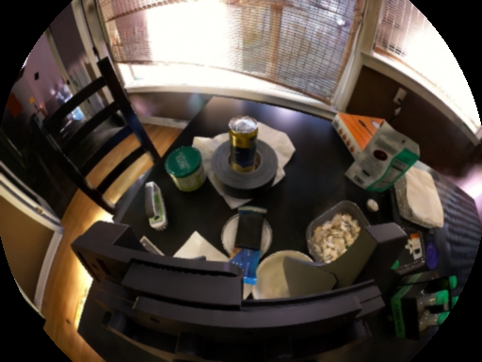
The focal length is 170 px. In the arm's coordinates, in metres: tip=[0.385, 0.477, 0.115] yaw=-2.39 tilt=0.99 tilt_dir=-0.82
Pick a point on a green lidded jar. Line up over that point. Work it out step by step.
Green lidded jar: at (200, 177)
Where the gripper would land: (244, 268)
Gap right in the picture: about -0.101 m
Gap up in the picture: about 0.198 m
Picture right, in the arm's axes = (cos(yaw), sin(yaw)) = (cos(-2.39), sin(-2.39)) = (-0.731, -0.683)
Picture up, in the arm's axes = (-sin(yaw), cos(yaw)) = (0.683, -0.731)
Move = gap right * picture right + gap up * picture up = -0.101 * (-0.731, -0.683) + 0.198 * (0.683, -0.731) = (0.209, -0.076) m
Target = tip + move = (0.385, 0.477) + (0.209, -0.076) = (0.594, 0.401) m
Length of the move = sqrt(0.209^2 + (-0.076)^2) = 0.222 m
Lined up to begin with (within 0.02 m)? 0.222 >= 0.02, so no
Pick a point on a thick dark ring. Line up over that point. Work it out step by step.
Thick dark ring: at (265, 165)
Where the gripper would land: (244, 268)
Gap right in the picture: about 0.047 m
Gap up in the picture: about 0.219 m
Picture right, in the arm's axes = (cos(yaw), sin(yaw)) = (cos(-2.39), sin(-2.39)) = (-0.731, -0.683)
Picture up, in the arm's axes = (-sin(yaw), cos(yaw)) = (0.683, -0.731)
Move = gap right * picture right + gap up * picture up = 0.047 * (-0.731, -0.683) + 0.219 * (0.683, -0.731) = (0.115, -0.192) m
Target = tip + move = (0.385, 0.477) + (0.115, -0.192) = (0.500, 0.285) m
Length of the move = sqrt(0.115^2 + (-0.192)^2) = 0.224 m
Lined up to begin with (within 0.02 m)? 0.224 >= 0.02, so no
